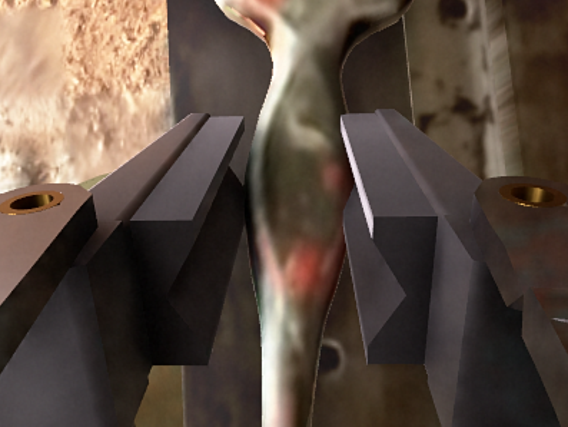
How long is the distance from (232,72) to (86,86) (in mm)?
1098

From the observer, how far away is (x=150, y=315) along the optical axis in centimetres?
6.3

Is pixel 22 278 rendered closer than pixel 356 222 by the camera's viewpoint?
Yes

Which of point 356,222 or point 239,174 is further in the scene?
point 239,174

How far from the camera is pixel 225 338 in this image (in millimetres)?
130

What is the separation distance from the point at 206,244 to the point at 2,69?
1.27 meters

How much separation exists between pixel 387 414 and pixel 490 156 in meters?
0.07

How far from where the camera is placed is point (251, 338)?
5.12 inches

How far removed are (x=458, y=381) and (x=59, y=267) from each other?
0.04 meters

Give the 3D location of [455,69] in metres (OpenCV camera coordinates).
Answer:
(0.050, -0.042, 0.137)

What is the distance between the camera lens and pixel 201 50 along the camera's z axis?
0.14 m

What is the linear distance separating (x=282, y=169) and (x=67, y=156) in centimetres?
111.8

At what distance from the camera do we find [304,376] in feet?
0.34

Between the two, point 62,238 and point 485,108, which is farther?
point 485,108

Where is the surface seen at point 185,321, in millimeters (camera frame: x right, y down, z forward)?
(-13, 14, 63)

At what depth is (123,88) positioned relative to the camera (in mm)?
1100

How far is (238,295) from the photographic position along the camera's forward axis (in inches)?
5.15

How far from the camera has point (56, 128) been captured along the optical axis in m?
1.10

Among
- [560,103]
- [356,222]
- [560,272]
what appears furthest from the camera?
[560,103]

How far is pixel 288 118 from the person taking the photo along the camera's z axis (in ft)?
0.34

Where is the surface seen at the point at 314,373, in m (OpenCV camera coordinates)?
(0.006, 0.033, 0.104)

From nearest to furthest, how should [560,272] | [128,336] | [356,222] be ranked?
1. [560,272]
2. [128,336]
3. [356,222]

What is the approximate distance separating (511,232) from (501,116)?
0.11 meters
